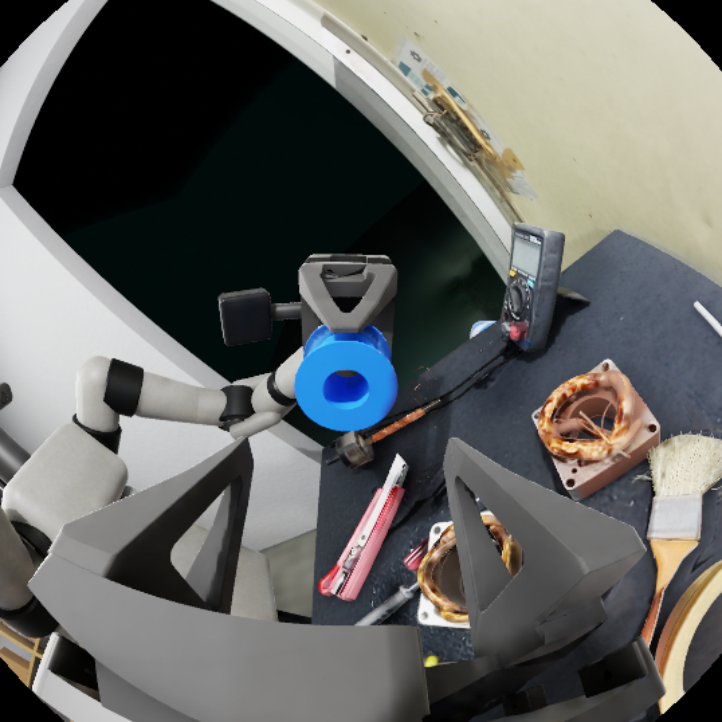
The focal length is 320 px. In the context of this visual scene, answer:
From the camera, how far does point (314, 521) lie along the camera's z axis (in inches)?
57.37

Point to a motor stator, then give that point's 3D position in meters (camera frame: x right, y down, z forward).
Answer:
(636, 431), at (0.172, 0.044, 0.144)

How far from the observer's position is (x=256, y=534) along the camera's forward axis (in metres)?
1.567

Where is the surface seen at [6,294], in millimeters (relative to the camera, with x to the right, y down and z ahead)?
(-1460, -276, 706)

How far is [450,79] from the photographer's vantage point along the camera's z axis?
0.361 metres

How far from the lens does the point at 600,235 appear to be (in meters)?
0.357

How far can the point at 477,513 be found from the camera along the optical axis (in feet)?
0.312

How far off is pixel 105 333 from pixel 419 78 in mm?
1151

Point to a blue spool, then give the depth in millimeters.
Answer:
(375,385), 153 millimeters

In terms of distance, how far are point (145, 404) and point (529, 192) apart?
768mm

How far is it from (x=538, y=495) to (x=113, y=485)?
462mm

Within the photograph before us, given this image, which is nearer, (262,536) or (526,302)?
(526,302)

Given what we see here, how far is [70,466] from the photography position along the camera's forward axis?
0.869 feet

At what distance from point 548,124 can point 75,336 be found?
1406 millimetres

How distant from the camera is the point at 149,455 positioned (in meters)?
1.187

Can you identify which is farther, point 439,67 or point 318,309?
point 439,67

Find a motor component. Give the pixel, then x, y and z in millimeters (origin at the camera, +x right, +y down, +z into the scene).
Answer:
[354,455], at (-7, 110, 362)

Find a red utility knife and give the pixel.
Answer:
(354, 564)

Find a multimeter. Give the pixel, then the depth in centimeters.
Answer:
(524, 278), 27.1 centimeters

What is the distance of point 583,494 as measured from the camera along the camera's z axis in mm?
169

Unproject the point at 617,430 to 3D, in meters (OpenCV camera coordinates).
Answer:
(0.158, 0.042, 0.150)

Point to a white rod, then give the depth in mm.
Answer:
(698, 305), 161 mm

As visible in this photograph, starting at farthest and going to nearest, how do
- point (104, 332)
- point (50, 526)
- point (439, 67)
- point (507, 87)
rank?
point (104, 332) > point (439, 67) > point (507, 87) > point (50, 526)
